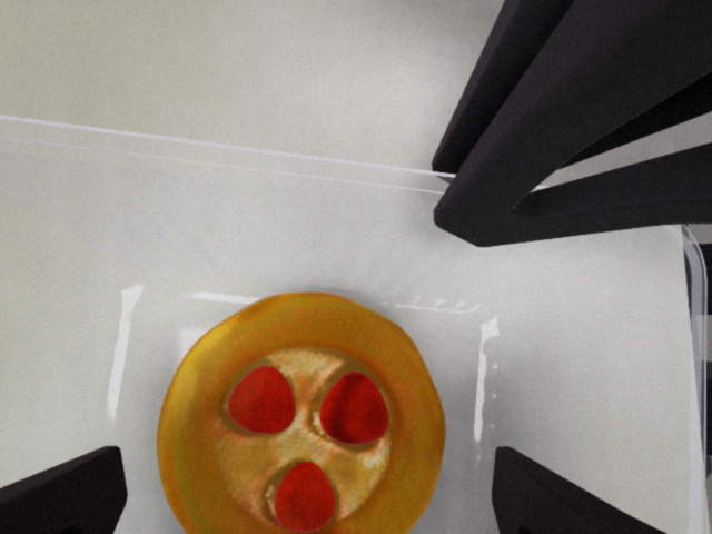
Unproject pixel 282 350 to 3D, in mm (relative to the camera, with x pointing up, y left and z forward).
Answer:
(-22, 19, 108)

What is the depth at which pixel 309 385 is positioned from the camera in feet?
0.35

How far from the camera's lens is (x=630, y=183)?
6.8cm

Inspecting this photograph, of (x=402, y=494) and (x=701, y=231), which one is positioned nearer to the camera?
(x=402, y=494)

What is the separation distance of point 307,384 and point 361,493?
0.03 metres

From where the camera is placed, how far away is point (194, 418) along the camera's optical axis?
10.2 cm

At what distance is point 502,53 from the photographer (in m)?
0.07

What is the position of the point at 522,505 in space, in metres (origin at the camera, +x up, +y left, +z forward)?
(-0.043, -0.030, 0.075)

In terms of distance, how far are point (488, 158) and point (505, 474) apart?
62mm

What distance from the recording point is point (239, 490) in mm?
104

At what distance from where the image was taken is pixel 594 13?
0.04m

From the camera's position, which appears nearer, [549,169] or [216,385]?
[549,169]

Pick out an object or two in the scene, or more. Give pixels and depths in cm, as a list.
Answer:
- tart [292,414]: 10.3 cm

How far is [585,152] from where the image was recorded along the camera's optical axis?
8.4 cm

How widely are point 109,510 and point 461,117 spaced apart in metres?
0.10

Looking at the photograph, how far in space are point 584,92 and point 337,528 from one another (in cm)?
10.6

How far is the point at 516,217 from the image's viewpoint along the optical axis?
0.07 m

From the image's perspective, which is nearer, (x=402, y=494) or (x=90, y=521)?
(x=90, y=521)
